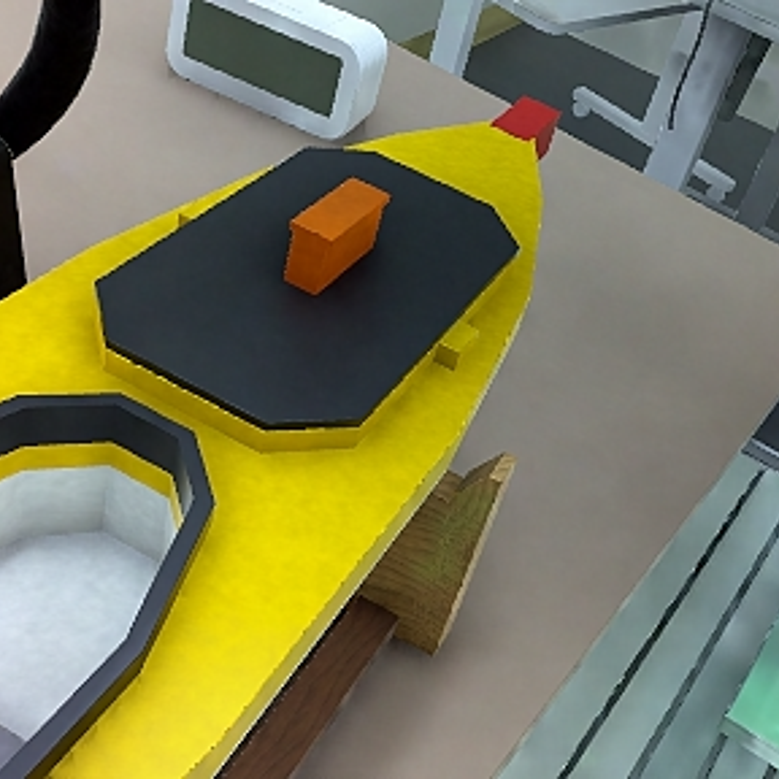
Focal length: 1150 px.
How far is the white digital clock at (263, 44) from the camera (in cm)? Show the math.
Actual size ~ 14.2 cm
Edges: (173, 6), (378, 94)
Size in pixels = sqrt((378 - 173)**2 + (94 - 6)**2) = 223 px
Depth = focal length * actual size / size in pixels = 1150 * 14.2 / 223 = 73.2 cm
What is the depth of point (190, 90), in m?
0.764
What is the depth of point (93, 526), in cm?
33.7
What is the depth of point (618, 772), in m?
0.609
